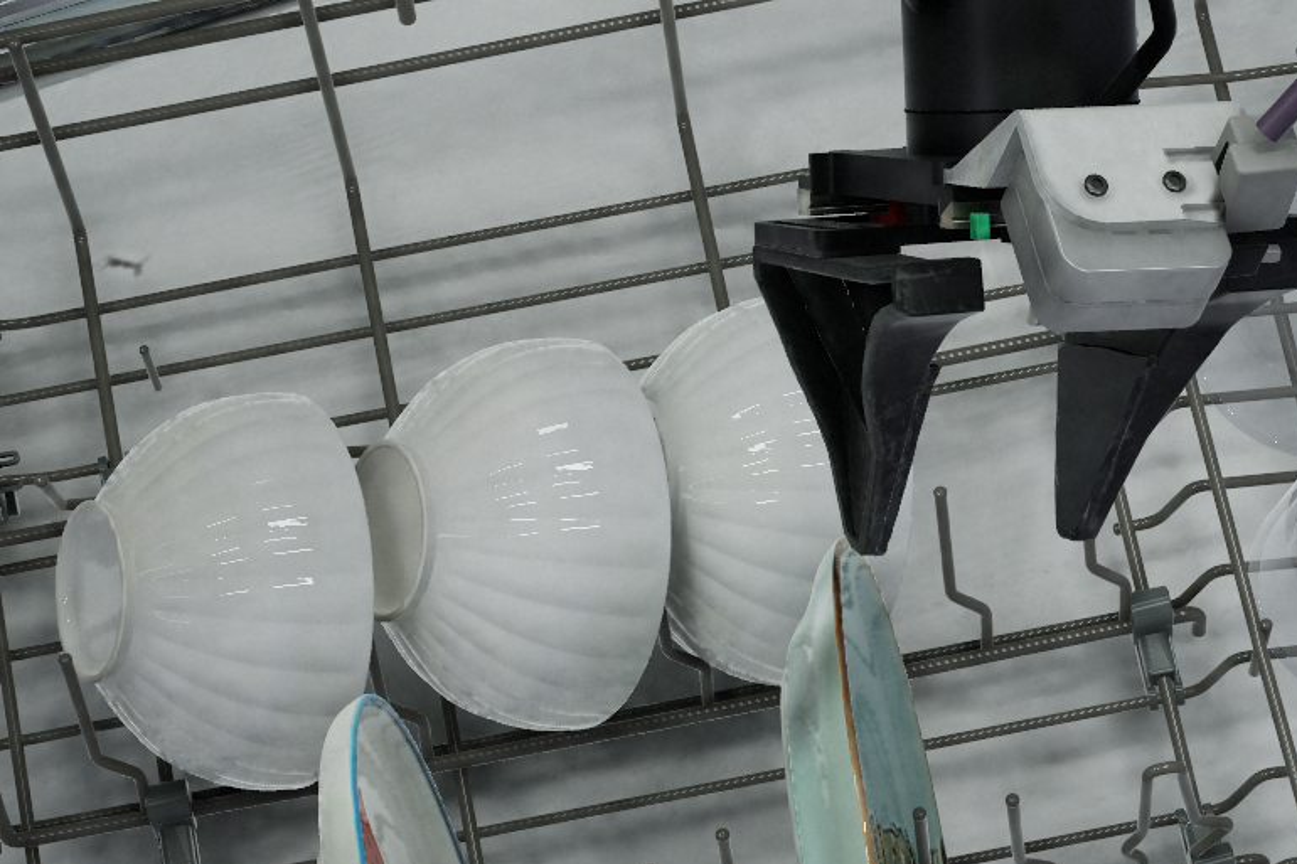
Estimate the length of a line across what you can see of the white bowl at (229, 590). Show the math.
Actual span ~ 11.4 cm
Edges: (214, 399), (214, 783)
Span in pixels = 783 - 399 = 384 px
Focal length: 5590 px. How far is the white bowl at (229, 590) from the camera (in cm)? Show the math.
Distance from the camera = focal length * actual span / span in pixels = 5590 * 11.4 / 384 = 166.0 cm
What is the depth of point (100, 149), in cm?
183.8
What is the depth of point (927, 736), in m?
1.749
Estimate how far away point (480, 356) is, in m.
1.679
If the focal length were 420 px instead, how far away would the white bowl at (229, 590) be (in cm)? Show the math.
Distance from the camera = focal length * actual span / span in pixels = 420 * 11.4 / 384 = 12.5 cm
